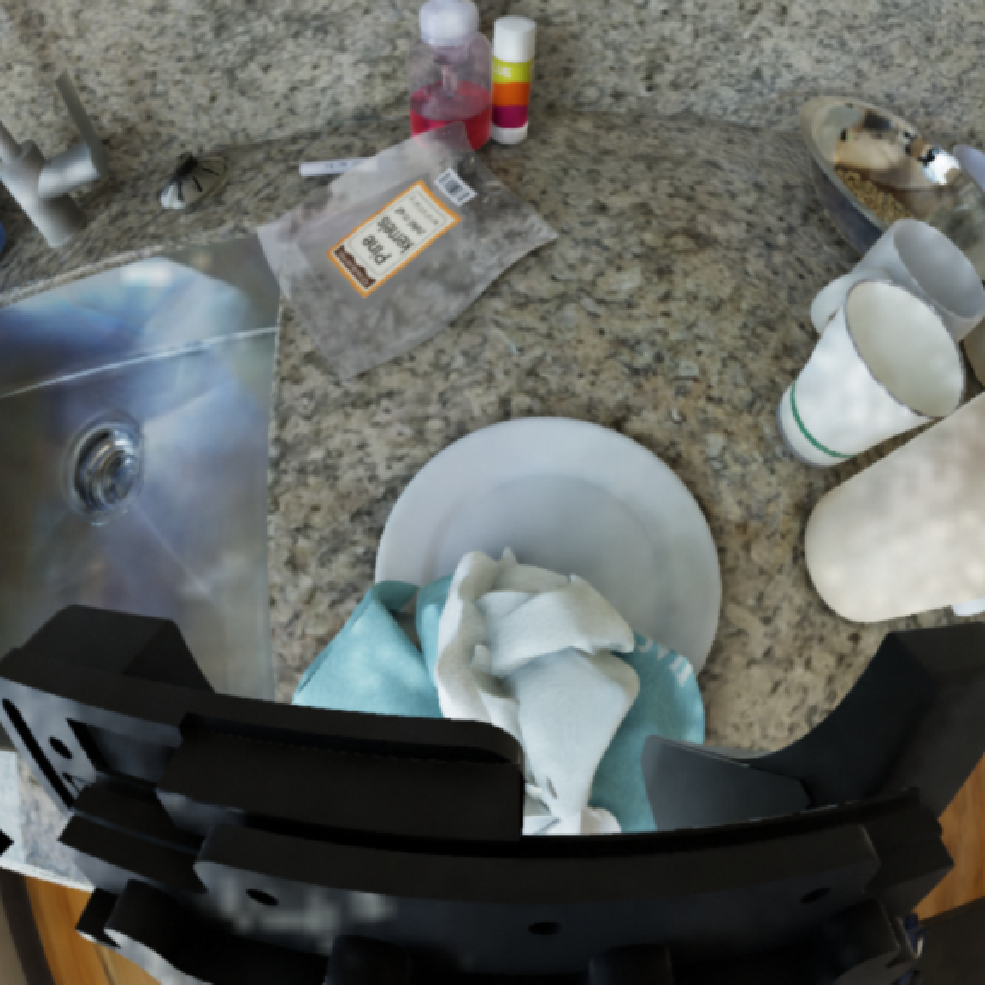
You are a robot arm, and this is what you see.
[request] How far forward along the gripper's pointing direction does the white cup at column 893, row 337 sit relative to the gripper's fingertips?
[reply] 0.193 m
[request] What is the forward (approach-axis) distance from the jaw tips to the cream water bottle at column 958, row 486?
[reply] 0.060 m
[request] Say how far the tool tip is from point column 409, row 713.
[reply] 0.096 m
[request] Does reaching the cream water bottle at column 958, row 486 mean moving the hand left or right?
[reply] right
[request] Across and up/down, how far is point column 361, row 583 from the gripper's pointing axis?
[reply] 0.088 m left, then 0.033 m down
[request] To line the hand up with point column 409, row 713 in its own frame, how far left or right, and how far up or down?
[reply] 0.049 m left, then 0.052 m down
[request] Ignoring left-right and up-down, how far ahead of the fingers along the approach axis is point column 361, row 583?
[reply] 0.143 m
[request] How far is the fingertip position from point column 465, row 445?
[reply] 0.193 m
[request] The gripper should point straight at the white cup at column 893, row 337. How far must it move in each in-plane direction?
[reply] 0.234 m right, then 0.106 m up
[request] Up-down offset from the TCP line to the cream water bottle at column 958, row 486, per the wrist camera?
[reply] 0.059 m up
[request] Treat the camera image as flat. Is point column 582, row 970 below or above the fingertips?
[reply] below
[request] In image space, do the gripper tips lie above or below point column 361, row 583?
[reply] below
